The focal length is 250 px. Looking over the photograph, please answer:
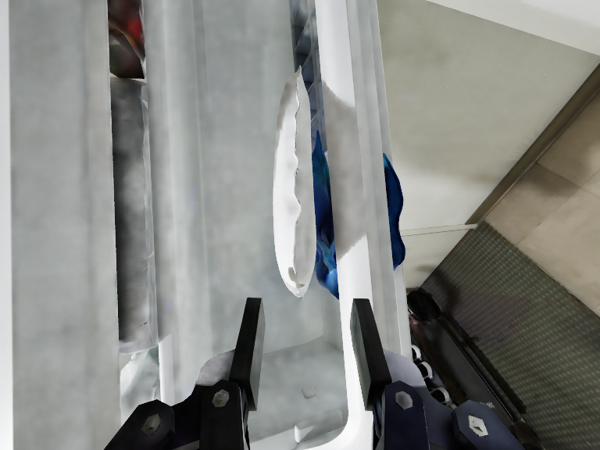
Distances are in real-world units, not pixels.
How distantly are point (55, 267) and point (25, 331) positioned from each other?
0.027 meters

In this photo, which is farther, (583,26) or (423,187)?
(423,187)

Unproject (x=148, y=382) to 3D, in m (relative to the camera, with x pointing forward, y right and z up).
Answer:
(0.154, -0.095, -0.098)

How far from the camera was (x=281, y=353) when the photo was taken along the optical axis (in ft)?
0.958

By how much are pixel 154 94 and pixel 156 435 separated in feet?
0.576

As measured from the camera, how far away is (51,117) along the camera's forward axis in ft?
0.375

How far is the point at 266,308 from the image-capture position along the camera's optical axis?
11.47 inches

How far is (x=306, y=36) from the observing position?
27.1cm

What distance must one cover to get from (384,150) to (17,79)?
22.2cm

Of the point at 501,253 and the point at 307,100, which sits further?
the point at 501,253

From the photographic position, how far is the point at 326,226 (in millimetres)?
168

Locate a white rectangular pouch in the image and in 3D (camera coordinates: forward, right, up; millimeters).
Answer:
(287,215), at (130, -7, 5)

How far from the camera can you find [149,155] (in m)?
0.161

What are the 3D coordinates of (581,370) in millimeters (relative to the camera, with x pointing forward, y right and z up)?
(1023, 1169, -605)

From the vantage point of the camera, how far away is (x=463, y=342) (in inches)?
55.38

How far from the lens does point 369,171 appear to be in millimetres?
176

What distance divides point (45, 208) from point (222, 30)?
0.296 meters

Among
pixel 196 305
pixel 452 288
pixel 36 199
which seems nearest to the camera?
pixel 36 199
